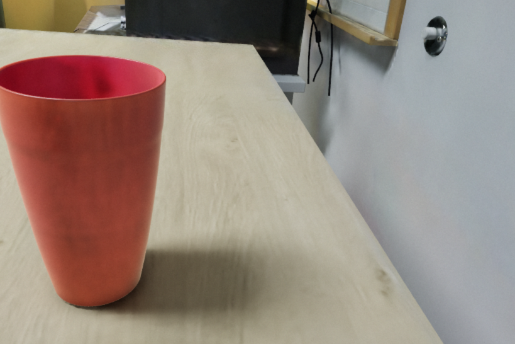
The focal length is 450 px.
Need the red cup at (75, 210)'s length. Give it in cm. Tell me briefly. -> Estimated 14.3 centimeters.
